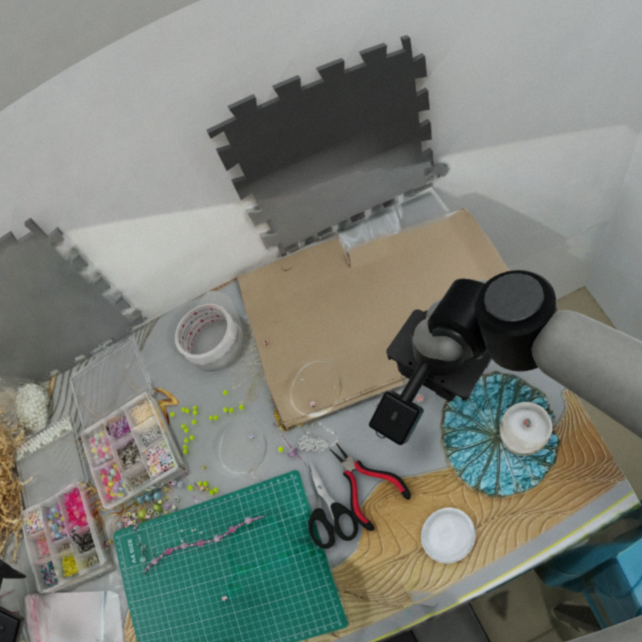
depth to point (428,312) (centimetres): 49.4
the white tape roll at (217,350) range from camera (centimetres): 73.1
depth offset point (84,600) relative to point (612,379) (centimetres): 32.5
